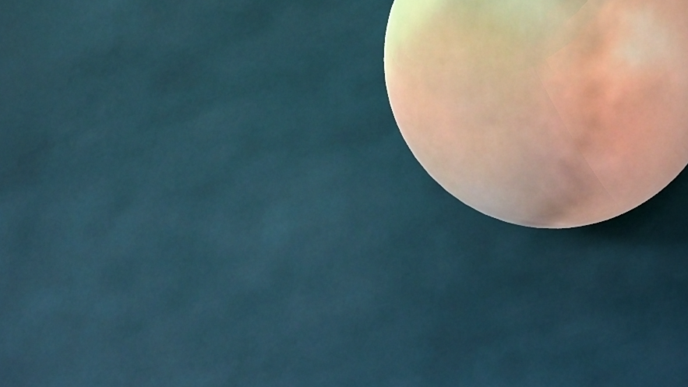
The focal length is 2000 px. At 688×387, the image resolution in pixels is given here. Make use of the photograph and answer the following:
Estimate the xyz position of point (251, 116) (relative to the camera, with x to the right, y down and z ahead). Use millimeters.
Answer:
(-22, -18, 466)

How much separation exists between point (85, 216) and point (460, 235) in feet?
0.362

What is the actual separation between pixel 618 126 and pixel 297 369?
0.092m

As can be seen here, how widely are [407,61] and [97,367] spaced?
117mm

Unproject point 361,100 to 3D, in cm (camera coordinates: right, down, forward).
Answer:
(0.4, -2.1, 44.9)

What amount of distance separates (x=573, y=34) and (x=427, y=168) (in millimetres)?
43

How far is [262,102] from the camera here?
46.8 centimetres

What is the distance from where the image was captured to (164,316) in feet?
1.426

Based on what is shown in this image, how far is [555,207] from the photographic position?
35.9 centimetres

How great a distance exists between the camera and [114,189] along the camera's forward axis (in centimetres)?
47.5

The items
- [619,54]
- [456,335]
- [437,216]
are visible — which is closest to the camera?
[619,54]

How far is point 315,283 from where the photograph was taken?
41.7cm

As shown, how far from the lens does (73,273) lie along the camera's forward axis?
0.462 meters

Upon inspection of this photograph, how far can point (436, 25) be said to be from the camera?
0.353 meters

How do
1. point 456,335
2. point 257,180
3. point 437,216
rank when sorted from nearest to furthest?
1. point 456,335
2. point 437,216
3. point 257,180

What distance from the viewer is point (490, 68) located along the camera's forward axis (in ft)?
1.136

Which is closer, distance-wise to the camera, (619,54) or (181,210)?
(619,54)

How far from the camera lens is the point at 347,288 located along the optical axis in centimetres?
41.0

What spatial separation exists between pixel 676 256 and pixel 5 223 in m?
0.187

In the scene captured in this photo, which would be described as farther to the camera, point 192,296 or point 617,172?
point 192,296

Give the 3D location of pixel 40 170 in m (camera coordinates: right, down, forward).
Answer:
(-0.076, -0.006, 0.497)

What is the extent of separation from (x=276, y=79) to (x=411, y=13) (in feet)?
0.374

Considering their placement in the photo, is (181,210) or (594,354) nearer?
(594,354)
